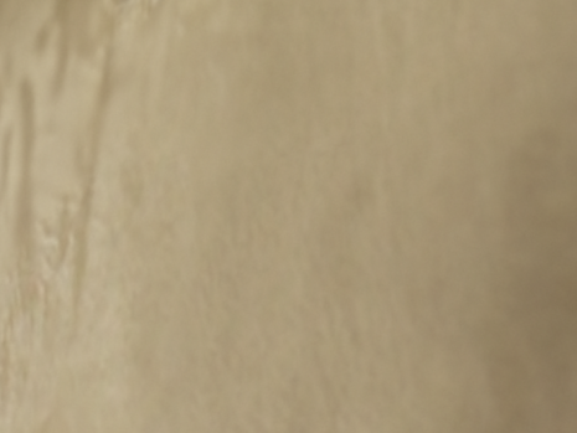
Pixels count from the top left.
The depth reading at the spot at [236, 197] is 158 millimeters.
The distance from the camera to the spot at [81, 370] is 173 millimeters.
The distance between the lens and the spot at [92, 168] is 184 millimeters.
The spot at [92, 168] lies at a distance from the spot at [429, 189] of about 66 millimeters.
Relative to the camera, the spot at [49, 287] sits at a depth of 184 millimeters.
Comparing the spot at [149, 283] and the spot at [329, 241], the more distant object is the spot at [149, 283].
